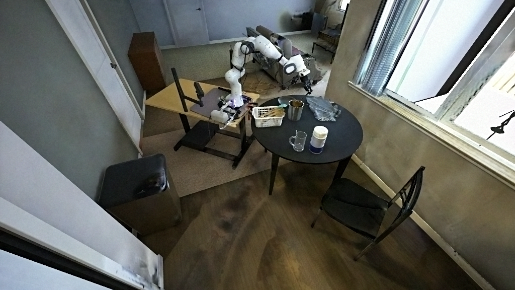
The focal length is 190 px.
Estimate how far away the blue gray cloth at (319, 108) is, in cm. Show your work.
True span ≈ 29.5 cm
Edge pixels: (309, 108), (337, 108)
Span in the image = 337 − 309 = 28 px
Depth = focal length × true span / span in the image = 190 × 29.5 / 28 = 200.2 cm
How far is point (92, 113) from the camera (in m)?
1.647
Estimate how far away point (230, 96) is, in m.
2.021
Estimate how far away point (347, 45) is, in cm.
216.2
